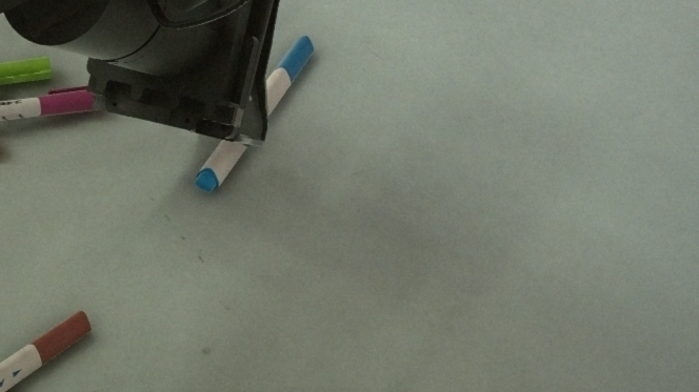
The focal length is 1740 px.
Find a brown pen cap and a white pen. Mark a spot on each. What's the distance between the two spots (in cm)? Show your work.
Brown pen cap: at (76, 327), depth ≈ 82.6 cm
White pen: at (216, 172), depth ≈ 90.1 cm
Difference across the image ≈ 9.4 cm
Depth difference = 90.1 - 82.6 = 7.5 cm
Distance = sqrt(difference across the image^2 + depth difference^2) = sqrt(9.4^2 + 7.5^2) = 12.0 cm
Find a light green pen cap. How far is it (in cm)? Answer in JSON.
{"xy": [32, 69], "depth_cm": 94.4}
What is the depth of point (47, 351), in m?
0.82
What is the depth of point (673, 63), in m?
1.00
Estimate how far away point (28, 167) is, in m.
0.91
